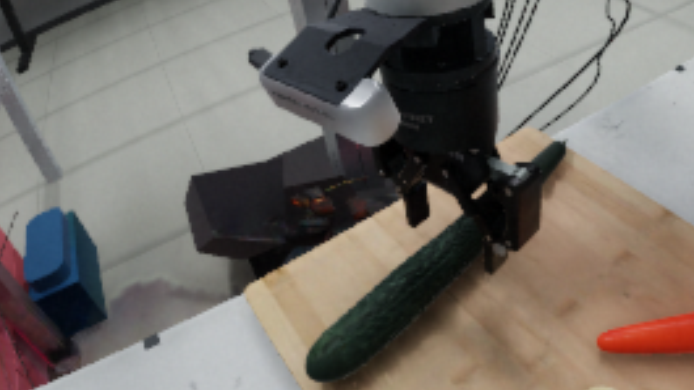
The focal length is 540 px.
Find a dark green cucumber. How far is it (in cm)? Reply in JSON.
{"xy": [451, 244], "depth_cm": 42.2}
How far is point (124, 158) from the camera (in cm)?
175.6
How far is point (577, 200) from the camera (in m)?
0.488
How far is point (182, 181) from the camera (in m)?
1.591
